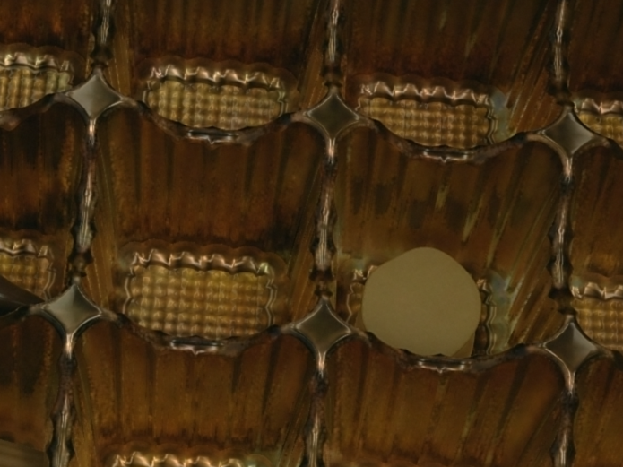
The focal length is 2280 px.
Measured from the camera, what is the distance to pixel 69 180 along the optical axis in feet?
1.388

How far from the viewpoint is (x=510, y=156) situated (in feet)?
1.363

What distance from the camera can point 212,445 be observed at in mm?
422

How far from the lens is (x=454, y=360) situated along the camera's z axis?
0.397 m

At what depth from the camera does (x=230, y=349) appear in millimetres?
394

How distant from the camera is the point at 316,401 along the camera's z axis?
387mm

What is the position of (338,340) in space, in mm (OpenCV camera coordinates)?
(5, 18, 387)

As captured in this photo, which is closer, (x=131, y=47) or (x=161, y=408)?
(x=161, y=408)

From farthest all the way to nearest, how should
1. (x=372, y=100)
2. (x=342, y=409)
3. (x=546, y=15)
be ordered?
(x=372, y=100) → (x=546, y=15) → (x=342, y=409)

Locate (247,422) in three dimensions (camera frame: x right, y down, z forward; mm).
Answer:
(-12, 34, 414)

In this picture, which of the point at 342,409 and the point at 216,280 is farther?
the point at 216,280

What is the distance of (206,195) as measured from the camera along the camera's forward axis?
0.429 metres

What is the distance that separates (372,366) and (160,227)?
2.54 inches

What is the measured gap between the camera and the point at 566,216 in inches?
16.17

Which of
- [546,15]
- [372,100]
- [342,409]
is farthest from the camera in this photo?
[372,100]

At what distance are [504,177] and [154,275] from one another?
0.237ft

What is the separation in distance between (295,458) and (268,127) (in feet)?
0.200

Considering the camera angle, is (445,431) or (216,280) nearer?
(445,431)

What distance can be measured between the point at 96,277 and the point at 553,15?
101 mm

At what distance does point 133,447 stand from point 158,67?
85 mm

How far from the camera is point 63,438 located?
384 millimetres

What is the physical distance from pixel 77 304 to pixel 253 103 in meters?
0.091

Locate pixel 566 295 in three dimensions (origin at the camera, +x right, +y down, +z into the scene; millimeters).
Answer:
(45, 11, 404)
